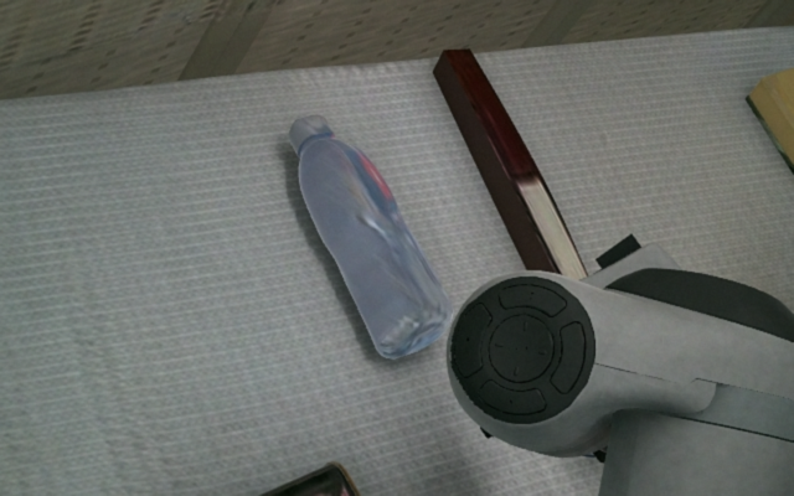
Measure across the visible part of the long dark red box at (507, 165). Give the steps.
Physical size ≈ 4.1 cm
Endpoints: (482, 178), (530, 155)
Size in the image = √((530 - 482)² + (178 - 155)²) = 53 px
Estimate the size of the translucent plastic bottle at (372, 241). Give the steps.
Physical size ≈ 16.8 cm
Endpoints: (319, 134), (424, 347)
Size in the image = √((424 - 319)² + (347 - 134)²) = 237 px
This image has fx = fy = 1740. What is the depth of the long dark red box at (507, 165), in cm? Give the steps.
Distance from the camera = focal length × physical size / size in the image = 1740 × 4.1 / 53 = 134.6 cm
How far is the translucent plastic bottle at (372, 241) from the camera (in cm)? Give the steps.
Distance from the camera = focal length × physical size / size in the image = 1740 × 16.8 / 237 = 123.3 cm
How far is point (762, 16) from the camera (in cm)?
214.3
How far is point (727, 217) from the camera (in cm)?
143.3
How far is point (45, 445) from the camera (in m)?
1.068
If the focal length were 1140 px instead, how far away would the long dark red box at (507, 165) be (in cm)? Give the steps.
Distance from the camera = focal length × physical size / size in the image = 1140 × 4.1 / 53 = 88.2 cm
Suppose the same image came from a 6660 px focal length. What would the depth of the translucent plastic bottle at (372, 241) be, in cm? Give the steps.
Distance from the camera = focal length × physical size / size in the image = 6660 × 16.8 / 237 = 472.1 cm
